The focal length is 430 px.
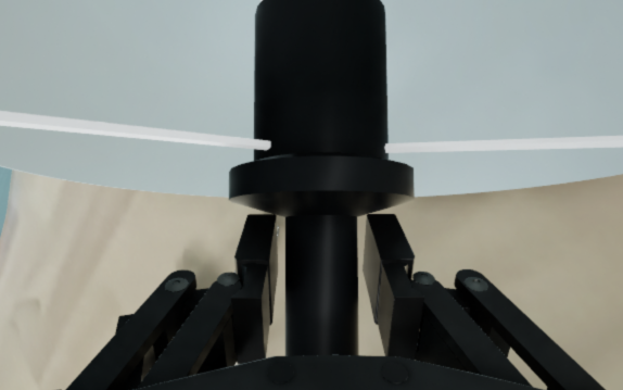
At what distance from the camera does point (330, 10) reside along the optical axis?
96 millimetres

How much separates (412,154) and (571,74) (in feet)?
0.199

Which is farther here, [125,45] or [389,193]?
[125,45]

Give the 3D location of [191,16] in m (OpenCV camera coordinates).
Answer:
(-0.045, -0.067, 0.161)

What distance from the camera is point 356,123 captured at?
0.095 m

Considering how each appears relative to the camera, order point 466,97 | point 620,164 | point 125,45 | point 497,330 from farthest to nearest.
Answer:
point 466,97 > point 125,45 > point 620,164 > point 497,330

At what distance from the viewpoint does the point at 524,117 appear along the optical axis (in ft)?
0.473

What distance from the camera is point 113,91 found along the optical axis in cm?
13.7

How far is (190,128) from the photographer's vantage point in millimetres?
162

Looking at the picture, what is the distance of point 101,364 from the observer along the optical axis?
0.067 meters

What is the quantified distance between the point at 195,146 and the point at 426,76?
94mm

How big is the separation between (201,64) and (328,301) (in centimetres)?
11.0

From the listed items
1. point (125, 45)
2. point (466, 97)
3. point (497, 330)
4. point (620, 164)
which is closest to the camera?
point (497, 330)

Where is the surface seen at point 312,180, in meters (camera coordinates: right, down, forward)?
(0.000, -0.003, 0.086)

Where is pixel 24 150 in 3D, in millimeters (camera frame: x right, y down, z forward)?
(-72, -11, 107)

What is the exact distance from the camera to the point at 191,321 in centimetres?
7.6

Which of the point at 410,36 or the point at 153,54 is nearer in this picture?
the point at 153,54

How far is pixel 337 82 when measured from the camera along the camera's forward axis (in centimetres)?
9.4

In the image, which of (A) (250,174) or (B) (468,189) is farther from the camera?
(B) (468,189)

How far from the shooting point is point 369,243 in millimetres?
107

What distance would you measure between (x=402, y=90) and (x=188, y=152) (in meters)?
0.088

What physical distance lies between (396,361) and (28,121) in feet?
0.217
